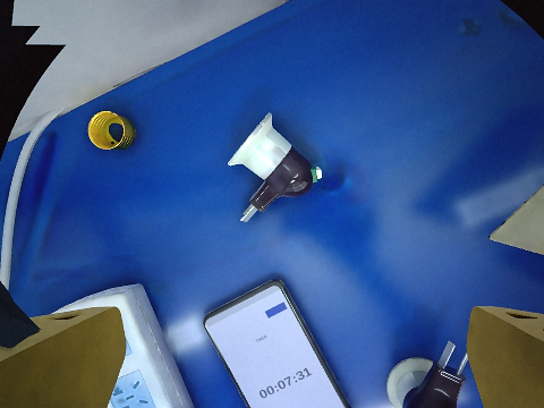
(1) Based on this photo, what's the distance between the plug-in electrical fixture at (275, 170) and the spot at pixel (237, 232)? Use cm.
Solution: 7.1
(2) Estimate depth: the plug-in electrical fixture at (275, 170). Use cm.
Solution: 27.7
(3) At what distance from the camera does the phone at (261, 346) appear? Use cm.
Solution: 31.2
(4) Camera distance of the gold threaded socket shell at (98, 137)? Use cm.
Solution: 32.4
